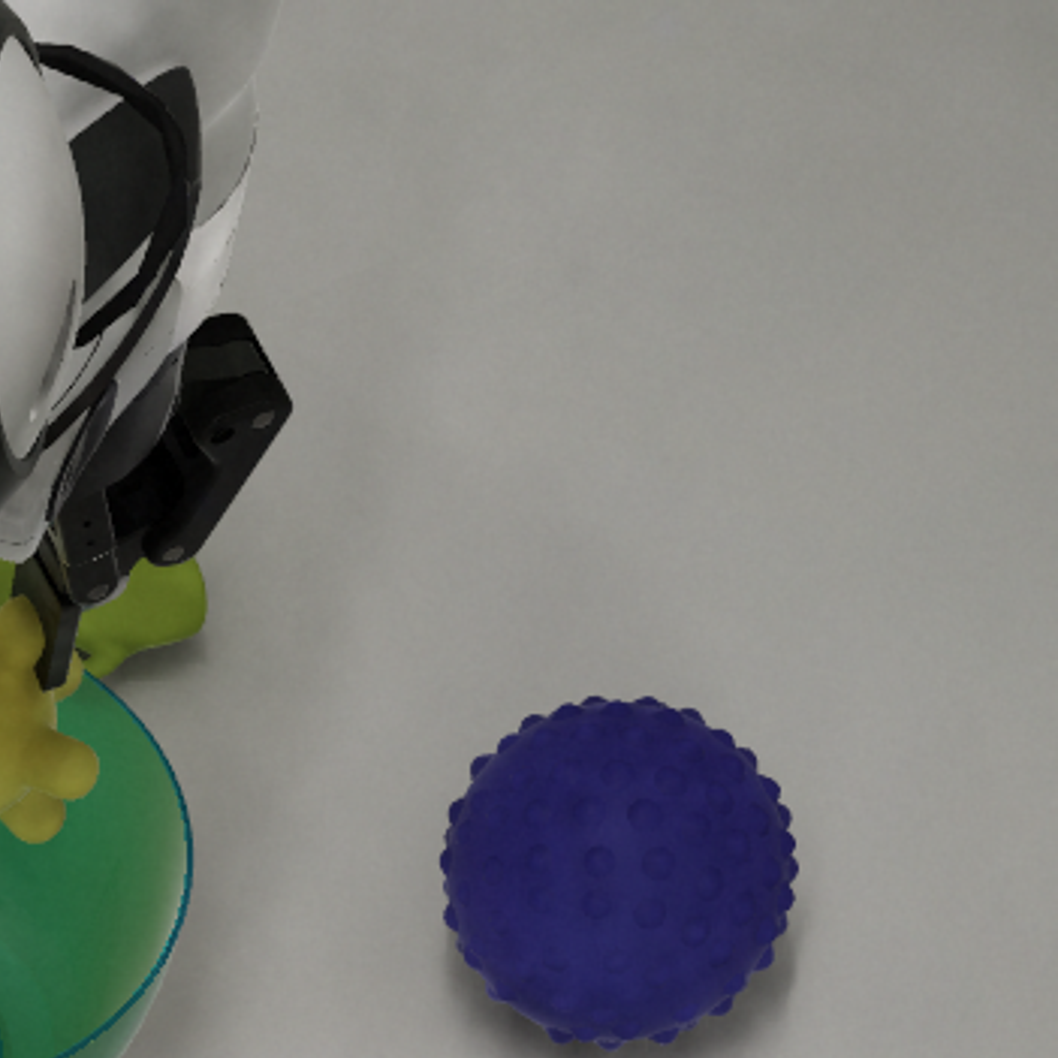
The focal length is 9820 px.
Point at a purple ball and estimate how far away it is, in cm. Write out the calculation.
Location: (688, 893)
Edges: (446, 874), (795, 874)
Apparent size = 795 − 446 = 349 px
True size ≈ 8.3 cm
Distance = focal length × true size / apparent size = 9820 × 8.3 / 349 = 233.5 cm
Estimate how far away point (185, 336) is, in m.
2.09
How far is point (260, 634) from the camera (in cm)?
246.4
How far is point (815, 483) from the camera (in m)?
2.49
